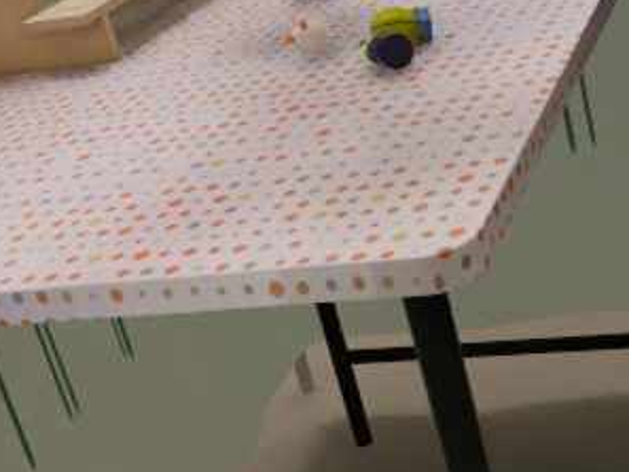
<question>I need to know which of the spot at pixel (132, 284) and the purple yellow toy fruit at (401, 49) is farther from the camera.
A) the purple yellow toy fruit at (401, 49)
B) the spot at pixel (132, 284)</question>
<answer>A) the purple yellow toy fruit at (401, 49)</answer>
<question>I need to know which of the spot at pixel (265, 13) and the spot at pixel (310, 415) is farther from the camera.
A) the spot at pixel (310, 415)
B) the spot at pixel (265, 13)</question>
<answer>A) the spot at pixel (310, 415)</answer>
<question>I need to know which of the spot at pixel (498, 426) and the spot at pixel (68, 66) is farther from the camera.
A) the spot at pixel (68, 66)
B) the spot at pixel (498, 426)</question>
<answer>B) the spot at pixel (498, 426)</answer>
<question>I need to know which of the spot at pixel (322, 420) and the spot at pixel (134, 89) is farther from the camera.
A) the spot at pixel (322, 420)
B) the spot at pixel (134, 89)</question>
<answer>A) the spot at pixel (322, 420)</answer>
<question>how far away is the spot at pixel (310, 415) from the purple yellow toy fruit at (401, 49)
A) 1.2 metres
B) 1.8 metres</question>
<answer>A) 1.2 metres</answer>
